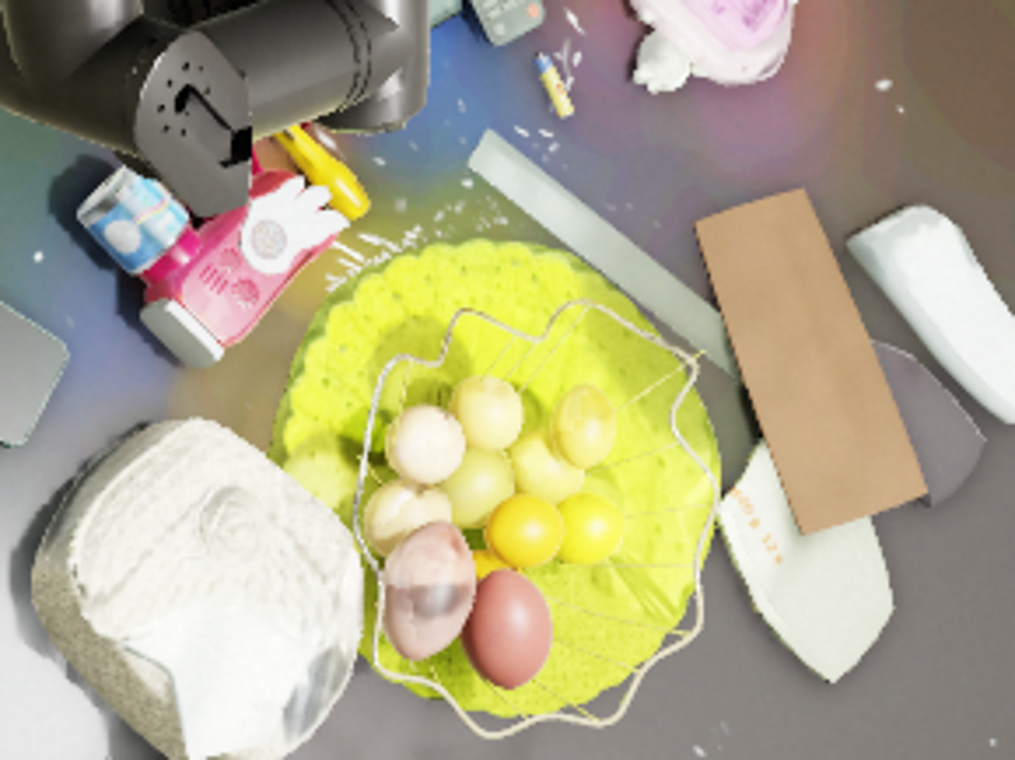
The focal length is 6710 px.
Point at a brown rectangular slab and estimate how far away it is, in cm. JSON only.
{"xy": [820, 474], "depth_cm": 445.7}
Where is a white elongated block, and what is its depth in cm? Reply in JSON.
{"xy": [932, 288], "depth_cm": 451.9}
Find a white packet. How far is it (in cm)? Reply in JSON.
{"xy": [820, 625], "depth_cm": 444.8}
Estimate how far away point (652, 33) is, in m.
4.484
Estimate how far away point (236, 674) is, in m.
4.201
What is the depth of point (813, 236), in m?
4.508
